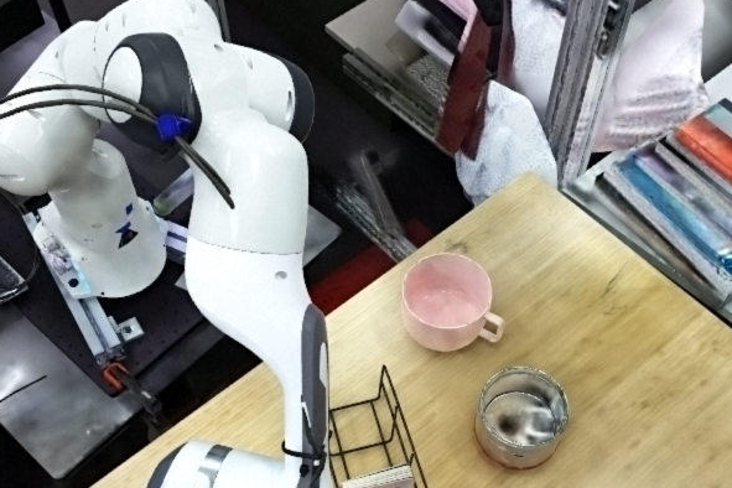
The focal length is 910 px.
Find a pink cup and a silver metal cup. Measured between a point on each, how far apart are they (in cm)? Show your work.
Pink cup: pixel (450, 305), depth ≈ 135.7 cm
Silver metal cup: pixel (512, 420), depth ≈ 123.4 cm
Offset in the image plane ≈ 17.0 cm
Depth offset = 135.7 - 123.4 = 12.3 cm
Straight-line distance = √(offset in the image plane² + depth offset²) = √(17.0² + 12.3²) = 21.0 cm
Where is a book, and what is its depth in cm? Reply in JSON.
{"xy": [666, 252], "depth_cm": 143.8}
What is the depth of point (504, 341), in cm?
133.0
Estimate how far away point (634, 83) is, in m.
1.49
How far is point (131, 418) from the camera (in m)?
1.34
